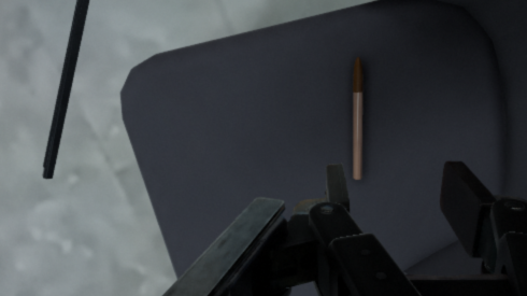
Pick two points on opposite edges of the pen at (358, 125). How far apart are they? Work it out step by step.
True span ≈ 12.7 cm
Opposite edges: (358, 57), (358, 179)
Span in pixels = 179 - 57 = 122 px
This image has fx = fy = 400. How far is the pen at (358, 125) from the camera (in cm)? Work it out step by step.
Distance = focal length · true span / span in pixels = 400 · 12.7 / 122 = 41.6 cm
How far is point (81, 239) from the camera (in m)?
1.064
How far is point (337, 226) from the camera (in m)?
0.113
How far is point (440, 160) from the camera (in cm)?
43.1
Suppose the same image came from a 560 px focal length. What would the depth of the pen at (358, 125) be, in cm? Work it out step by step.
Distance = focal length · true span / span in pixels = 560 · 12.7 / 122 = 58.3 cm
